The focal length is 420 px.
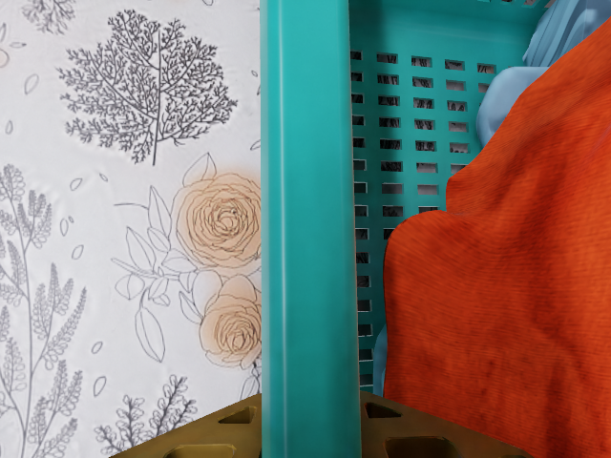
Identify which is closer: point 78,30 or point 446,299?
point 446,299

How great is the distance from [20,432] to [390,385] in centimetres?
12.4

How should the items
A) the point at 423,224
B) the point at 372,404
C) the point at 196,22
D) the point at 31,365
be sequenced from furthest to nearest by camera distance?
the point at 196,22, the point at 31,365, the point at 423,224, the point at 372,404

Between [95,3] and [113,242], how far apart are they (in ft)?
0.30

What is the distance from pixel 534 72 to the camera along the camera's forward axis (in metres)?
0.17

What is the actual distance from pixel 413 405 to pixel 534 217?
0.06 meters

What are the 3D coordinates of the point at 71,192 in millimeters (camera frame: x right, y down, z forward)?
(-85, -13, 154)

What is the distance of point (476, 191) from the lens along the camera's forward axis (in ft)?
0.40

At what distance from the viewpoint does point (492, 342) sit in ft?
0.39

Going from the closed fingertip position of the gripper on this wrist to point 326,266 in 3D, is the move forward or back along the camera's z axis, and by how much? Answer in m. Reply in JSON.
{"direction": "back", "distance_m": 0.035}

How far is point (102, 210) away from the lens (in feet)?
0.51

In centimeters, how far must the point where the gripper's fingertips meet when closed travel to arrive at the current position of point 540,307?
7.0

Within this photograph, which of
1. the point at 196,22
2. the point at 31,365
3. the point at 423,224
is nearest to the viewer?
the point at 423,224

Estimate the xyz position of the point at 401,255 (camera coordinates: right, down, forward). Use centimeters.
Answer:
(2.6, 0.7, 11.5)

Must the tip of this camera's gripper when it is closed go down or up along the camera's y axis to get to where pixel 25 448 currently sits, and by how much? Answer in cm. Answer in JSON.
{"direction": "down", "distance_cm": 3.5}

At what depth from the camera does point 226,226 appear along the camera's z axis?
164 mm

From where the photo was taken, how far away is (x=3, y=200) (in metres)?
0.15

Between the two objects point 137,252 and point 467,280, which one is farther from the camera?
point 137,252

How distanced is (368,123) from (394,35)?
0.138ft

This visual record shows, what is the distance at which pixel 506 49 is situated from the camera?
19.4 cm

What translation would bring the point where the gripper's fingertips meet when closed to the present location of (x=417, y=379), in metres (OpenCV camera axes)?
(0.030, 0.004, 0.029)

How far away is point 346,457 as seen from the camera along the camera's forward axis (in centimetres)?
5.4

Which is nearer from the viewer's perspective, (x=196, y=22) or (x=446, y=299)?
(x=446, y=299)

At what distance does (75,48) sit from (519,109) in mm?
157

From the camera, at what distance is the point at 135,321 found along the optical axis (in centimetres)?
15.4

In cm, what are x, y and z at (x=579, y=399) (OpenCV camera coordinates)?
(7.5, 4.7, 11.7)
